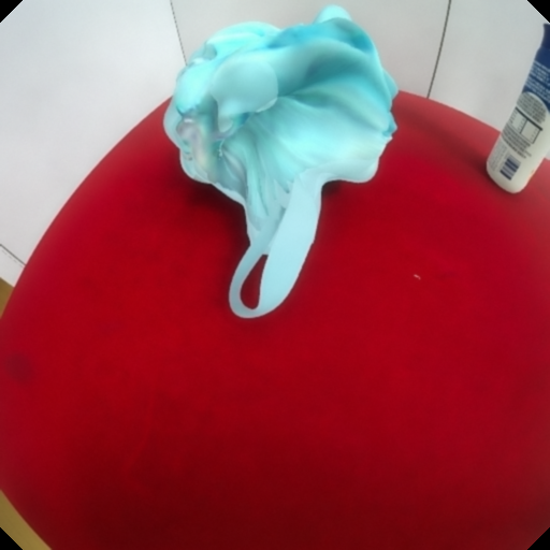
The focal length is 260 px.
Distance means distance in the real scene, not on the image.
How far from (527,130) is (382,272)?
0.640 feet

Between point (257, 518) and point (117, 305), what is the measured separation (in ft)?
0.481

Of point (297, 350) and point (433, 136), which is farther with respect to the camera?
point (433, 136)

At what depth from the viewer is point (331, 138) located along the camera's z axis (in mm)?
100

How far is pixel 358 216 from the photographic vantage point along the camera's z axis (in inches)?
6.43

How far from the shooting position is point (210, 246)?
15.9 centimetres

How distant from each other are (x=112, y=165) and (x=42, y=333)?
0.186 meters

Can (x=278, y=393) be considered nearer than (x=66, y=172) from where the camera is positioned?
Yes

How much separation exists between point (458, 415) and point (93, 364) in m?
0.212

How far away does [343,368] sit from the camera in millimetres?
118

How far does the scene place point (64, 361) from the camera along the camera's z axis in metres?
0.125

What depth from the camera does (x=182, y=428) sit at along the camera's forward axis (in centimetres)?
10.8

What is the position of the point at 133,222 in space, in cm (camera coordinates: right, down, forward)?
(-11.0, -4.1, 17.7)

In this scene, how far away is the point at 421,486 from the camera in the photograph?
0.083 m

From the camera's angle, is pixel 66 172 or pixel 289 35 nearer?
pixel 289 35

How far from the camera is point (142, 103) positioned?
0.284 meters

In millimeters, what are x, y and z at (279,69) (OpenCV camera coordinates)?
(2, -82, 80)
